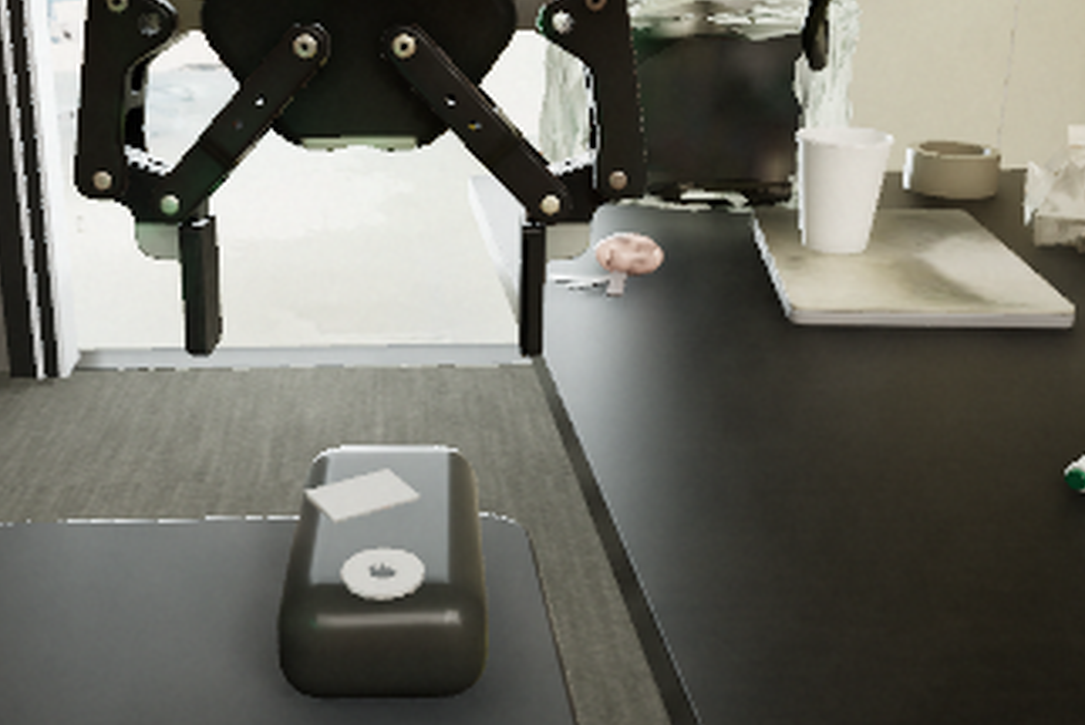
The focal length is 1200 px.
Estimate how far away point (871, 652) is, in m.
0.545
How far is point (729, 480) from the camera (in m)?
0.701
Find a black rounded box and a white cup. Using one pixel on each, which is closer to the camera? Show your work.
Black rounded box: pixel (392, 537), depth ≈ 33.7 cm
White cup: pixel (840, 214), depth ≈ 106.2 cm
Comparison: 33.7 < 106.2
Closer: black rounded box
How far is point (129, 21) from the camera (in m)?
0.314
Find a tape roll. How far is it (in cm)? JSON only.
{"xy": [931, 163], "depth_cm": 133.9}
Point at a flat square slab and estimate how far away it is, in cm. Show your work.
Location: (911, 271)
Edge pixels: (769, 268), (1031, 268)
Span in pixels = 1031 - 769 = 262 px
Physical span ≈ 22.7 cm
Depth = focal length × physical span / span in pixels = 1200 × 22.7 / 262 = 104.0 cm
